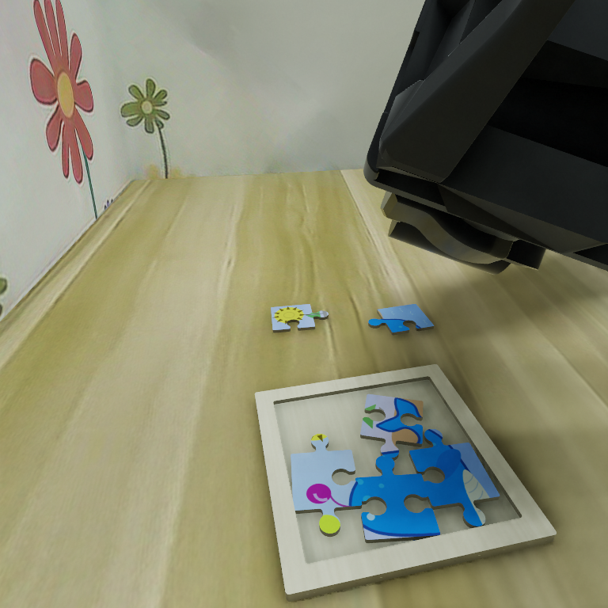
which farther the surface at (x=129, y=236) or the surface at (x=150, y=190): the surface at (x=150, y=190)
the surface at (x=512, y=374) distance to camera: 273 millimetres
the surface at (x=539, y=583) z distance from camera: 172 millimetres
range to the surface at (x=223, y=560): 183 millimetres
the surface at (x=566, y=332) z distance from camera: 307 millimetres
